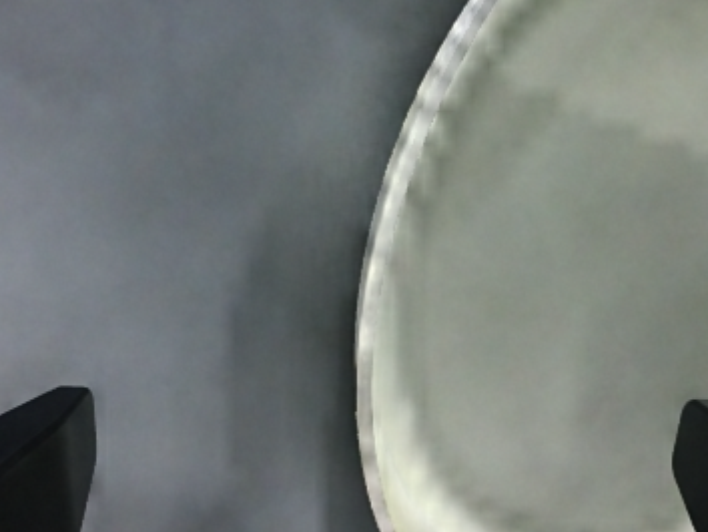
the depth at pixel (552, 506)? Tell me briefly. Around 0.216 m.
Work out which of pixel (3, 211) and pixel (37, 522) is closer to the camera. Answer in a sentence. That's pixel (37, 522).
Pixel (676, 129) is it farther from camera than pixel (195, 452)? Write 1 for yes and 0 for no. 1
